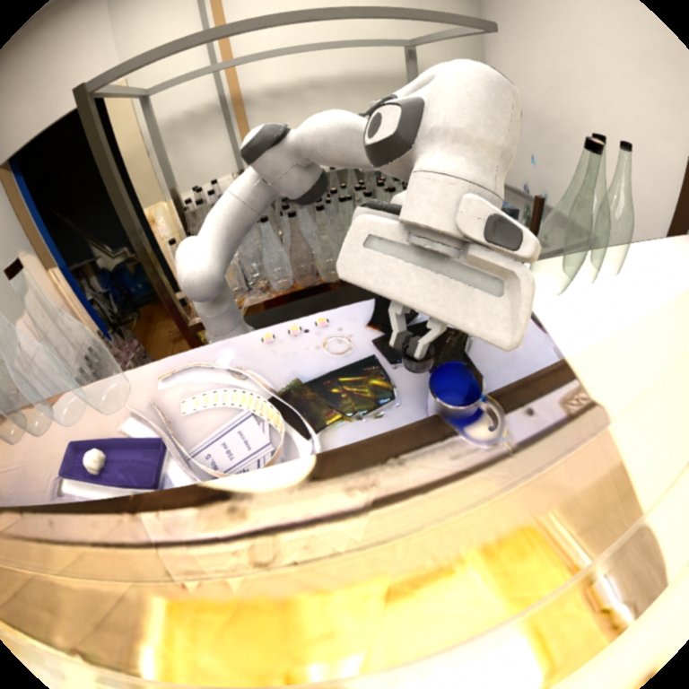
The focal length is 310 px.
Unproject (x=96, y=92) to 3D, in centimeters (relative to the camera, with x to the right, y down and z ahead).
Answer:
(-73.0, -74.1, 49.0)

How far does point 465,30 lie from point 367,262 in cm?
124.6

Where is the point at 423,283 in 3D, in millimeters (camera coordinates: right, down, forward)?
(71, -54, 269)

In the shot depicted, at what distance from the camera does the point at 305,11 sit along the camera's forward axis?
1.626 feet

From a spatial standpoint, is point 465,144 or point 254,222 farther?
point 254,222

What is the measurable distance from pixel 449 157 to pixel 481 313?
131 mm

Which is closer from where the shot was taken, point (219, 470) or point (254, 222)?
point (219, 470)

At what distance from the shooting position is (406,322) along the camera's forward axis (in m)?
0.468

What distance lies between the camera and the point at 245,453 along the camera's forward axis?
347 millimetres

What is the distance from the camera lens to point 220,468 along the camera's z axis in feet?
1.097

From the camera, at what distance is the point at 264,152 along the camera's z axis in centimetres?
51.7

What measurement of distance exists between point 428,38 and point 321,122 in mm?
1195

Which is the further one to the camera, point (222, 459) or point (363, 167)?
point (363, 167)

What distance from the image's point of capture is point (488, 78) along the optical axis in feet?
0.562

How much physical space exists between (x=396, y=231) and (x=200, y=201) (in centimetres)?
98.0

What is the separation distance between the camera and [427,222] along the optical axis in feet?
0.753

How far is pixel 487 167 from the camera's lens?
0.205 metres
